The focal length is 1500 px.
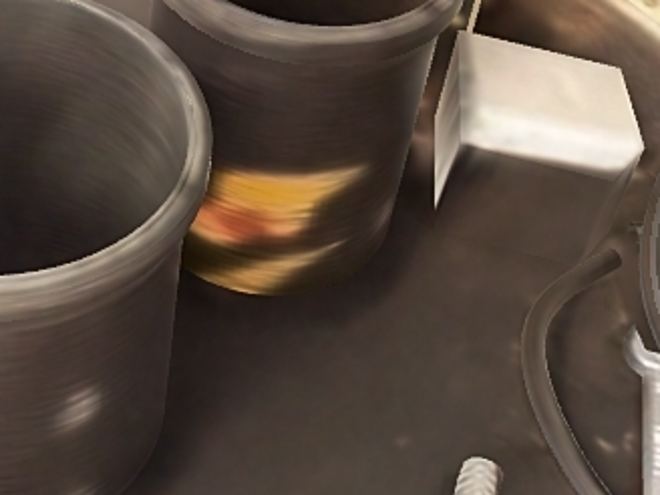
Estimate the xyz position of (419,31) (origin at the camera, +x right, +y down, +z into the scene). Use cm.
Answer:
(2.6, -6.2, 42.5)

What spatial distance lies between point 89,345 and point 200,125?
6.2 centimetres

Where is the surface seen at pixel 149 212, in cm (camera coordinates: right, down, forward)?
(-5.3, -1.0, 44.2)

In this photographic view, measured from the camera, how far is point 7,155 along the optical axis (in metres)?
0.453

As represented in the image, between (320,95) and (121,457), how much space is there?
11.9cm

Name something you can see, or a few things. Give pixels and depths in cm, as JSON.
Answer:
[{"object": "small white box", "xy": [544, 131], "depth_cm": 51.1}]

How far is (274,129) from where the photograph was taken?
446 millimetres

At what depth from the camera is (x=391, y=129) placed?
465 mm

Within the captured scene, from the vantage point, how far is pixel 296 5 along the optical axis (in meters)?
0.524

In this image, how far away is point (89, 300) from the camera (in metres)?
0.354

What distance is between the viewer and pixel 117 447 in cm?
42.6

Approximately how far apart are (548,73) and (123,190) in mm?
168

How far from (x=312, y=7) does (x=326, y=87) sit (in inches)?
3.85

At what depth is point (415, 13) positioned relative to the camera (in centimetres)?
42.6

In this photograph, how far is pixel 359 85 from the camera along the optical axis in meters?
0.437
